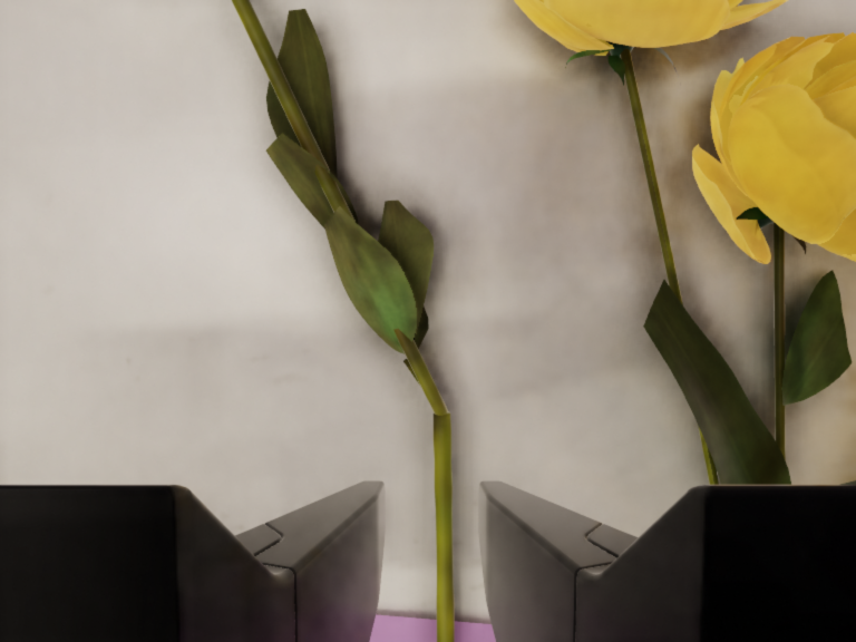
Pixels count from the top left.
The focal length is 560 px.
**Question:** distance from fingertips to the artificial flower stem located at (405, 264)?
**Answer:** 2.1in

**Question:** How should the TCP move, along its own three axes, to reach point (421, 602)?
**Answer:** left: 0.1in, down: 1.6in and forward: 1.5in

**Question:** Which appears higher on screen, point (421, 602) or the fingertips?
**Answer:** the fingertips

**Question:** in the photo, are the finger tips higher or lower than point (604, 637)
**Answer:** higher

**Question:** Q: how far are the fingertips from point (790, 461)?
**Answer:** 3.7in

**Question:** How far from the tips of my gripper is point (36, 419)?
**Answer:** 4.2in

